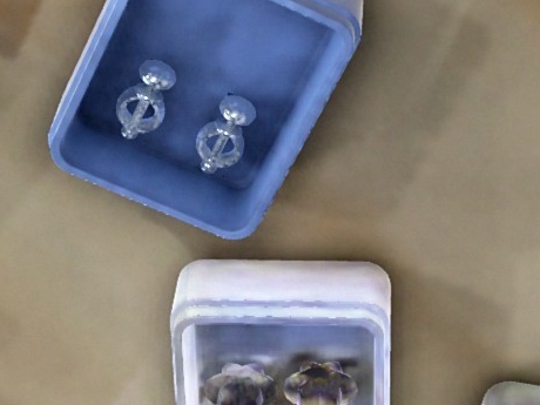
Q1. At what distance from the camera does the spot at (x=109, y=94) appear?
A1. It's 0.162 m away.

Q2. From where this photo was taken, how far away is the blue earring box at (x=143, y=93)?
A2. Roughly 0.157 m from the viewpoint.

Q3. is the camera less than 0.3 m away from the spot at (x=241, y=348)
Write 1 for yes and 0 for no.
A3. 1

